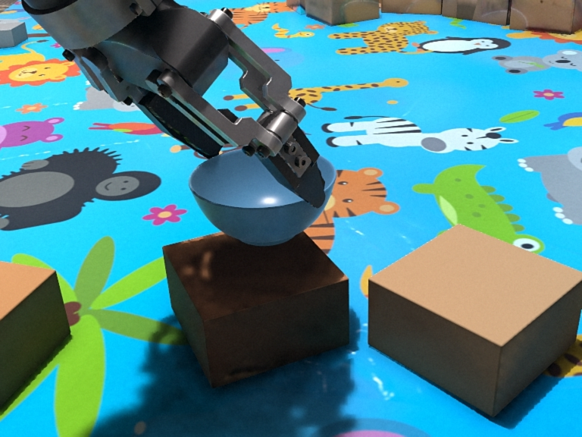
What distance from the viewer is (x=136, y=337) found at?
1.355 ft

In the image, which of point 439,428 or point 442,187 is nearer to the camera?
point 439,428

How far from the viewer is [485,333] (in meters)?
0.33

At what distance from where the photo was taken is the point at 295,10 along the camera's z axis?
1154 millimetres

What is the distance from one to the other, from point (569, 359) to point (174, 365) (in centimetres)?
21.5

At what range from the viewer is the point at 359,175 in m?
0.59

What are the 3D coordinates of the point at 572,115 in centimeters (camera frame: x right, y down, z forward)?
(27.7, -10.1, 69.1)

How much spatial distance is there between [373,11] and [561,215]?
0.65 metres

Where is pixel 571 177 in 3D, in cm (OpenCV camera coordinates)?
(22.8, -3.3, 57.1)

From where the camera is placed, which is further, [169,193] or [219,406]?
[169,193]

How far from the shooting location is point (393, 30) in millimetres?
1016

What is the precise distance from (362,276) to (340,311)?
0.259ft

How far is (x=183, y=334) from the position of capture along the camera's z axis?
41.4 centimetres

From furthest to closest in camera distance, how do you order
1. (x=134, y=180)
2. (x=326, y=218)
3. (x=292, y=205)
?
1. (x=134, y=180)
2. (x=326, y=218)
3. (x=292, y=205)

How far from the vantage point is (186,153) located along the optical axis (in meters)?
0.65

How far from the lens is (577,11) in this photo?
949 mm

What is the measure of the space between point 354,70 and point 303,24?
25.2cm

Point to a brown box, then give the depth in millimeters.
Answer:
[296,300], 368 millimeters
